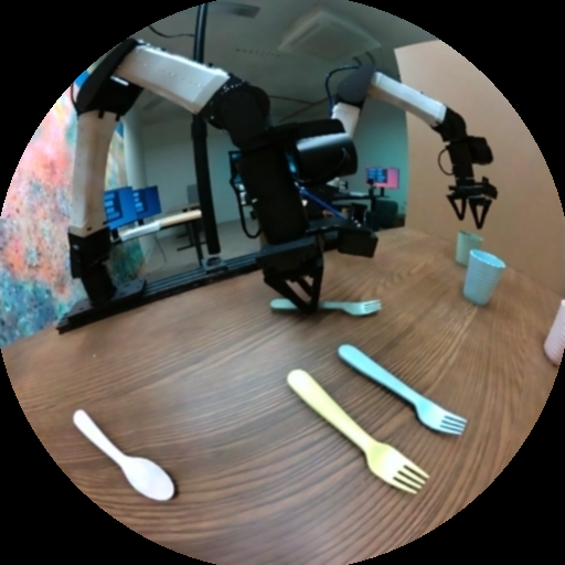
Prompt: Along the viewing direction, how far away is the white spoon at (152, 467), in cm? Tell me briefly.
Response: 8.7 centimeters, roughly.

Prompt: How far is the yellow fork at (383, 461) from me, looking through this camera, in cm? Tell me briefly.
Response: I'd say 9.4 centimeters.

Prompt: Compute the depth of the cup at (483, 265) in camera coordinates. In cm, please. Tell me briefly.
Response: Around 20.7 centimeters.

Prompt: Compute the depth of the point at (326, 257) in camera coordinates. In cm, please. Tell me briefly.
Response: The depth is 45.7 centimeters.

